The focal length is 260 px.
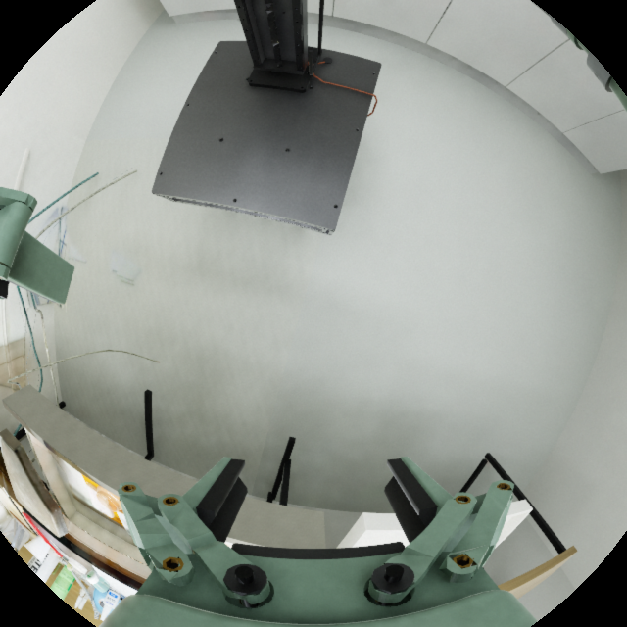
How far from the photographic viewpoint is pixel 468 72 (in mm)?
774

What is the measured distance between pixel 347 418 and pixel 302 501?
653 mm

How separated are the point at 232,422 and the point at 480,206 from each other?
1533 millimetres

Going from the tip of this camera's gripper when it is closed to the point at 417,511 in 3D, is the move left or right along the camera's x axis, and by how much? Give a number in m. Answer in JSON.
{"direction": "right", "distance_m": 0.038}

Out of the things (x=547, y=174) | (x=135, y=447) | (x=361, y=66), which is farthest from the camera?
(x=135, y=447)

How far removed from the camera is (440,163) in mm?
918

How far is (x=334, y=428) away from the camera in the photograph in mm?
1148

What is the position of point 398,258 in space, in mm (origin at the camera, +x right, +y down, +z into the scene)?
(340, -222, 1001)

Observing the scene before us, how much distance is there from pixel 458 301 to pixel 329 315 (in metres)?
0.581

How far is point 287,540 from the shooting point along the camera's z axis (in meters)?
0.318

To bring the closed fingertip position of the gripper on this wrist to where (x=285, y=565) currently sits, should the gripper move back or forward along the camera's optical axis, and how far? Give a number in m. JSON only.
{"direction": "back", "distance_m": 0.086}

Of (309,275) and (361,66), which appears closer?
(361,66)

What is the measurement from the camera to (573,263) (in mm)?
998

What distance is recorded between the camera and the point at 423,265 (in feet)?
3.301

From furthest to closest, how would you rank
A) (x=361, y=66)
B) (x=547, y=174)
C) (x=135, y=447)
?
(x=135, y=447)
(x=547, y=174)
(x=361, y=66)

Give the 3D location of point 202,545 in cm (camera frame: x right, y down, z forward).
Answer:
(-3.2, 6.6, 5.0)

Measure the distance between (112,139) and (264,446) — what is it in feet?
5.791

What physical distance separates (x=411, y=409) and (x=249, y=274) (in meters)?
0.952

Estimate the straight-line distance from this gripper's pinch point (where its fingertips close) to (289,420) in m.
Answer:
1.086

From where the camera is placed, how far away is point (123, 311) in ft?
3.374

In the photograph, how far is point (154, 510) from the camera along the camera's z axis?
0.063 metres

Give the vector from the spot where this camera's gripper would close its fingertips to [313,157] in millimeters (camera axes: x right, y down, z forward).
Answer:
(0, -483, 446)

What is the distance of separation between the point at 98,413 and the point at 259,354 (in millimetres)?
1183

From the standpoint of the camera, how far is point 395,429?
45.56 inches

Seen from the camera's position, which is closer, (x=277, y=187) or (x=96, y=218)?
(x=277, y=187)

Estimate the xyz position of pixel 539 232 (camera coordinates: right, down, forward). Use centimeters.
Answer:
(118.2, -42.3, 97.0)

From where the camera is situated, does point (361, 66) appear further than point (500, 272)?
No
